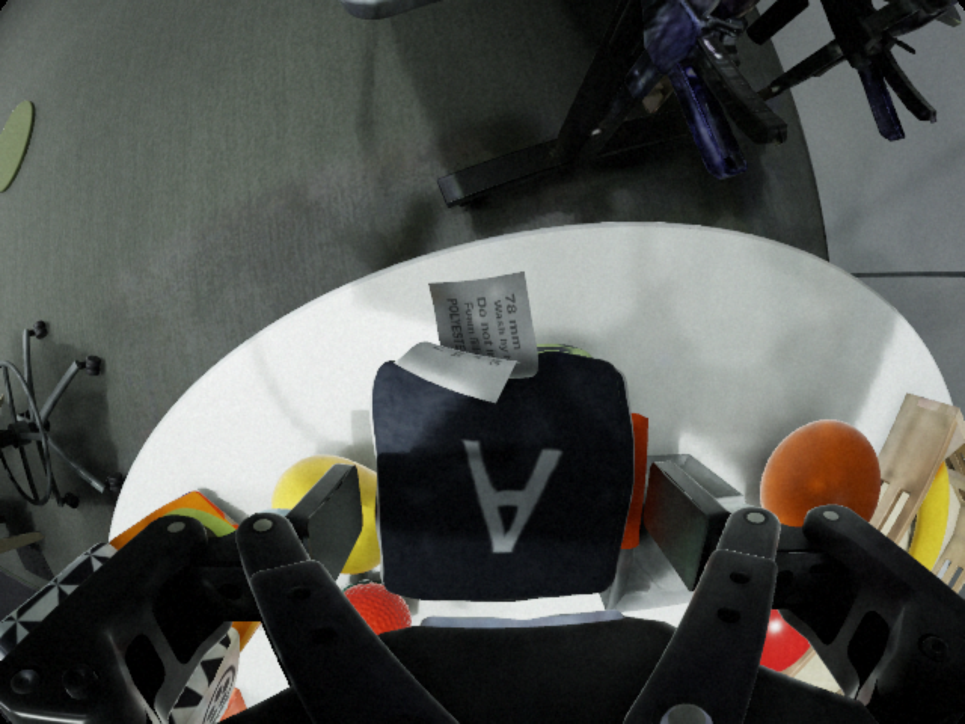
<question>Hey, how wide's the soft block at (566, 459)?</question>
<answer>7.9 centimetres</answer>
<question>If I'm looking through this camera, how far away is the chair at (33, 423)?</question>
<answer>77.9 centimetres</answer>
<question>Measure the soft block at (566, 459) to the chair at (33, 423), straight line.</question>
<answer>169.0 centimetres</answer>
